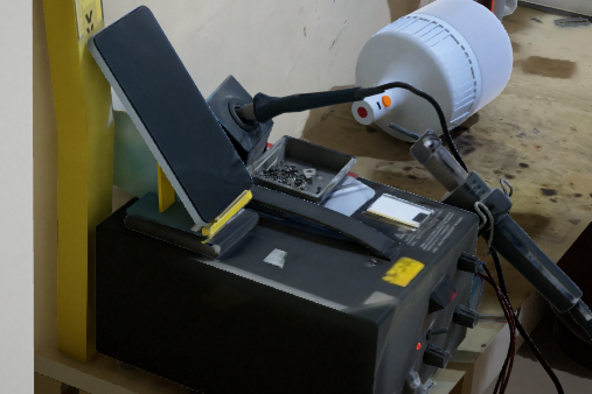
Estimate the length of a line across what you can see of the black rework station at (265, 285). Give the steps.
True size: about 31.2 cm
Edges: (96, 285), (471, 285)
Apparent size = 471 - 96 = 375 px
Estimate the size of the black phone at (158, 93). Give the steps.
True size: about 17.3 cm
Edges: (114, 21), (227, 206)
Apparent size = sqrt((227 - 114)^2 + (206 - 21)^2) = 217 px
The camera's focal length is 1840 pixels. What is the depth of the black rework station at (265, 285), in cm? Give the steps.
Distance from the camera = focal length * true size / apparent size = 1840 * 31.2 / 375 = 153.1 cm
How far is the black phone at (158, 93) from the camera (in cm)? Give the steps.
Distance from the camera = focal length * true size / apparent size = 1840 * 17.3 / 217 = 146.7 cm
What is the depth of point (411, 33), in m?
1.892
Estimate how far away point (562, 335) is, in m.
2.928
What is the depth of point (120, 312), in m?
1.514
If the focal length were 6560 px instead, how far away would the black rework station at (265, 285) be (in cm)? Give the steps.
Distance from the camera = focal length * true size / apparent size = 6560 * 31.2 / 375 = 545.8 cm
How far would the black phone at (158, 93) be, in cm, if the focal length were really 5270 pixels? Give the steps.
Distance from the camera = focal length * true size / apparent size = 5270 * 17.3 / 217 = 420.1 cm
